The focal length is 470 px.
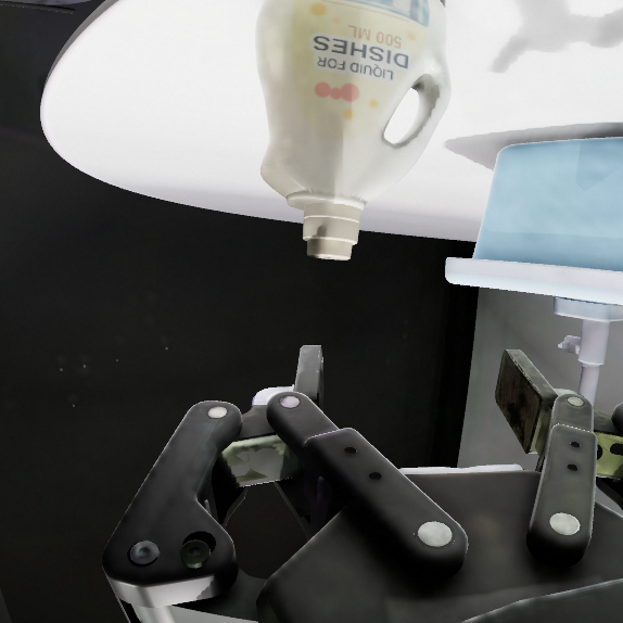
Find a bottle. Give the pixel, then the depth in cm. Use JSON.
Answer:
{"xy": [343, 88], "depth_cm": 11.8}

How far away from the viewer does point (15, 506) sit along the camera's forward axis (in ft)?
2.870

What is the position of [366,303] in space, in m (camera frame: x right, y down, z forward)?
(0.159, -0.024, 1.342)

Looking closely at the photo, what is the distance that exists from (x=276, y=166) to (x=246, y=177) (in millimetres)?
377

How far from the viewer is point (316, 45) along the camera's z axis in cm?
11.5

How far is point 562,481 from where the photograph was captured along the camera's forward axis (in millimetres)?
79

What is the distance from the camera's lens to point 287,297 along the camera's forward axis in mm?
1207

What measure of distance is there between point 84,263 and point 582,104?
3.203 feet

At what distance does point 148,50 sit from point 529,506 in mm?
224

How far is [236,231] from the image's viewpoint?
3.657 feet

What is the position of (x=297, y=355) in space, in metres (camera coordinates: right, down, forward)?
(-0.037, 0.117, 1.241)

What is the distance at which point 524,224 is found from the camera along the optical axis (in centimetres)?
25.3

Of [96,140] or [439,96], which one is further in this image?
[96,140]

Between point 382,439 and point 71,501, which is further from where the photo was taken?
point 382,439

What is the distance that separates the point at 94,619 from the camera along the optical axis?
0.978 m

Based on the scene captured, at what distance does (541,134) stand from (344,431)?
0.786ft

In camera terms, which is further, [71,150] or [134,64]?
[71,150]

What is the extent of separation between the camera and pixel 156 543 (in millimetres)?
71
